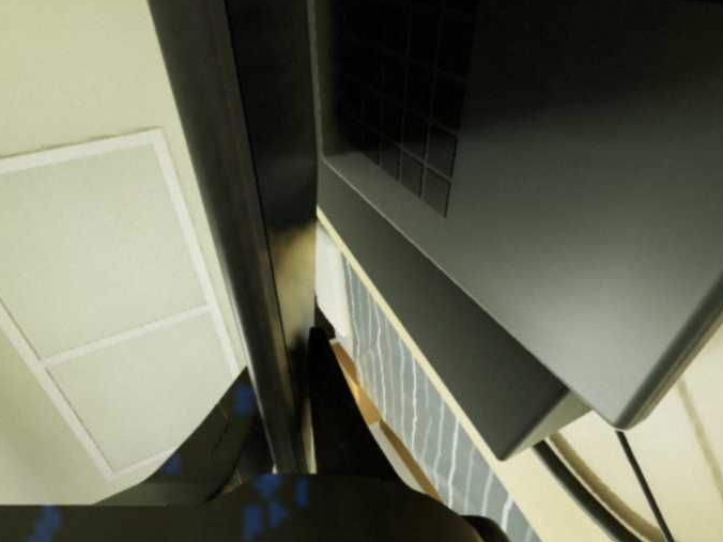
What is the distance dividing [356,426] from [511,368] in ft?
0.420

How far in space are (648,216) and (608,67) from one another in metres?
0.037

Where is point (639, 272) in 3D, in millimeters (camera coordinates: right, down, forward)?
(72, 0, 114)

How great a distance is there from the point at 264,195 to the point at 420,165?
0.437 ft

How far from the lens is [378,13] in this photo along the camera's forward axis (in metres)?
0.179

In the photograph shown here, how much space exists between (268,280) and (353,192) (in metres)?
0.239

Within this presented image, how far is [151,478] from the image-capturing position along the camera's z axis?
8.0 cm

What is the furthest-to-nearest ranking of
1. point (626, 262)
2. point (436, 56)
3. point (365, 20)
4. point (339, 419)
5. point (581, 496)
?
point (581, 496) → point (365, 20) → point (436, 56) → point (626, 262) → point (339, 419)

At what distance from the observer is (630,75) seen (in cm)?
10.1

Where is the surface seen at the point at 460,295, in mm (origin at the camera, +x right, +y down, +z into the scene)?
(50, 13, 219)

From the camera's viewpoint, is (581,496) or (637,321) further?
(581,496)

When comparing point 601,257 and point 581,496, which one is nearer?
point 601,257

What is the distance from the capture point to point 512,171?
141 millimetres

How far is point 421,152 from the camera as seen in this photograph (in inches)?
7.16

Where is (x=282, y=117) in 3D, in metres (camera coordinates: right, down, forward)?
(-0.017, -0.033, 0.091)

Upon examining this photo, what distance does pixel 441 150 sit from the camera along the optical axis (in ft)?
0.557

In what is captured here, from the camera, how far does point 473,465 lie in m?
1.684

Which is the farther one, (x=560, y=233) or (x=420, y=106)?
(x=420, y=106)

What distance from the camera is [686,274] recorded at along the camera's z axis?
0.341ft

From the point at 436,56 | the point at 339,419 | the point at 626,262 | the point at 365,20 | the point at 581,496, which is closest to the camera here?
the point at 339,419

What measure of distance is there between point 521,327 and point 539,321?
11 mm

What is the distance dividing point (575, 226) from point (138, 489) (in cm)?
12.7

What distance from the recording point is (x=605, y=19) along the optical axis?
0.334ft
